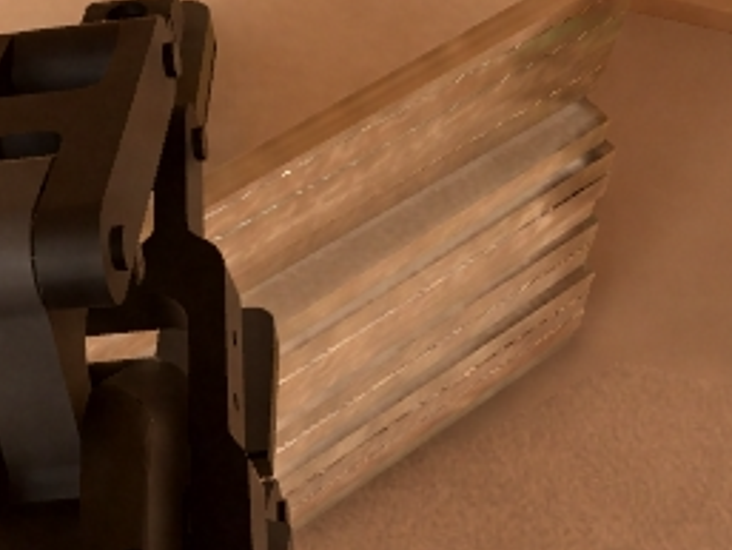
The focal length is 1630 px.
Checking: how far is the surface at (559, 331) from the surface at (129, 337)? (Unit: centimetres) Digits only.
17.6
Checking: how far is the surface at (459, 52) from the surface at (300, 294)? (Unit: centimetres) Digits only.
12.4
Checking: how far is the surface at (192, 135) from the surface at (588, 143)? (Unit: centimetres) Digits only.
25.1
